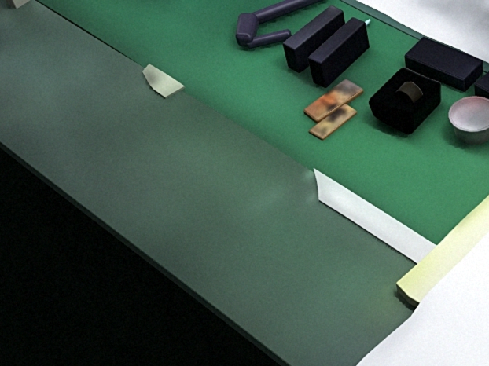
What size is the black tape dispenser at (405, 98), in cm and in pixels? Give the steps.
Real size: about 11.2 cm
Opposite edges: (384, 123), (426, 77)
Size in pixels = sqrt((426 - 384)^2 + (123 - 77)^2) = 62 px
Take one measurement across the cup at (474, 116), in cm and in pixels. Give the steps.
Real size: about 8.6 cm
Opposite edges: (466, 97), (485, 141)
Size in pixels = sqrt((485 - 466)^2 + (141 - 97)^2) = 48 px
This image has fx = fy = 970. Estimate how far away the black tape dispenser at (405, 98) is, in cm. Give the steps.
Depth = focal length * real size / size in pixels = 970 * 11.2 / 62 = 175.2 cm
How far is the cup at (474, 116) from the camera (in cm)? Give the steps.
Depth = focal length * real size / size in pixels = 970 * 8.6 / 48 = 173.8 cm
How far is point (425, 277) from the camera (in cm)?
147.9
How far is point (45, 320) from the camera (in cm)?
242.8
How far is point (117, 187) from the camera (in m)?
1.69
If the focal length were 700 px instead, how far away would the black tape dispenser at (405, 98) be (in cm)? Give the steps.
Depth = focal length * real size / size in pixels = 700 * 11.2 / 62 = 126.5 cm
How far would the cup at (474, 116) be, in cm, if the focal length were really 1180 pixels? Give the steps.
Depth = focal length * real size / size in pixels = 1180 * 8.6 / 48 = 211.4 cm
